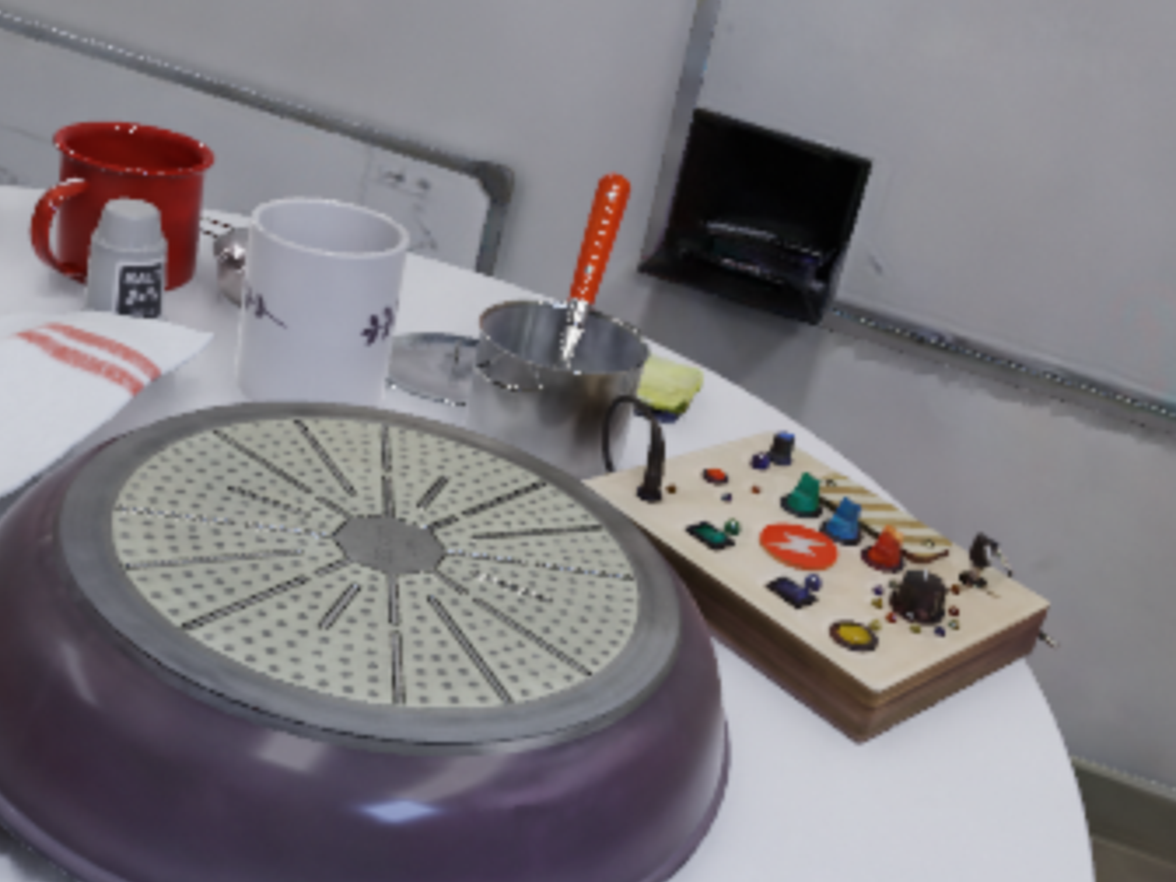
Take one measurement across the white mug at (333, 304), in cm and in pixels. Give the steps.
Actual size ≈ 7.9 cm
Opposite edges: (241, 295), (395, 311)
Apparent size = √((395 - 241)² + (311 - 295)²) = 155 px
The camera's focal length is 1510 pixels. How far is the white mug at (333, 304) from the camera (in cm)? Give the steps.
Distance from the camera = focal length × actual size / apparent size = 1510 × 7.9 / 155 = 77.0 cm
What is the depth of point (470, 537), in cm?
61.3
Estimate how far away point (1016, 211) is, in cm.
160.0
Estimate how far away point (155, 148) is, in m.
0.93
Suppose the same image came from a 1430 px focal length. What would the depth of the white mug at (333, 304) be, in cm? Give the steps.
Distance from the camera = focal length × actual size / apparent size = 1430 × 7.9 / 155 = 72.9 cm
